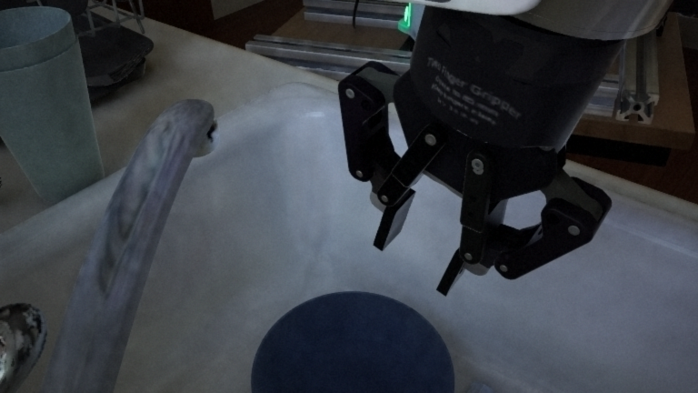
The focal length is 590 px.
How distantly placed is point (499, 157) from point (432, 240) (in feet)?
1.033

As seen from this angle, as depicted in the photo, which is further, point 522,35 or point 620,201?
point 620,201

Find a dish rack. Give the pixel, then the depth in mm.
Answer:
[79,10], 604 mm

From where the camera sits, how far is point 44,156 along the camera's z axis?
469 mm

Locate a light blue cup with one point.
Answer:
[33,25]

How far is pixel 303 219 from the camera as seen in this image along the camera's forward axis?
25.73 inches

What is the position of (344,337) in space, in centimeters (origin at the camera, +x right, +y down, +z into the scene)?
(-0.4, 13.8, 58.1)

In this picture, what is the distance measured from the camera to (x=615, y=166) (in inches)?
81.52

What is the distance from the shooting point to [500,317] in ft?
1.815

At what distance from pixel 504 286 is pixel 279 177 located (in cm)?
24.8

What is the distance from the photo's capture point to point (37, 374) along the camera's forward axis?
0.466 metres

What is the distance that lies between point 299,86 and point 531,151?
406mm

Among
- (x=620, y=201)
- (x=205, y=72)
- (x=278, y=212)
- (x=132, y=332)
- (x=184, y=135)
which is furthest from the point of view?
(x=205, y=72)

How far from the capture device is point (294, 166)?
62.0 cm

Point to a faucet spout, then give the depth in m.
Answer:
(98,288), 0.236 m

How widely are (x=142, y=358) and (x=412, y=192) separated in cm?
33.8

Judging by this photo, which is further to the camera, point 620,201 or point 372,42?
point 372,42

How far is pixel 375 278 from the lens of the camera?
0.641 metres

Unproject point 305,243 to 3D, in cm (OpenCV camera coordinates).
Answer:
(-4.9, 5.3, 66.9)

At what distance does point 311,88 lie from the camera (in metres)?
0.617
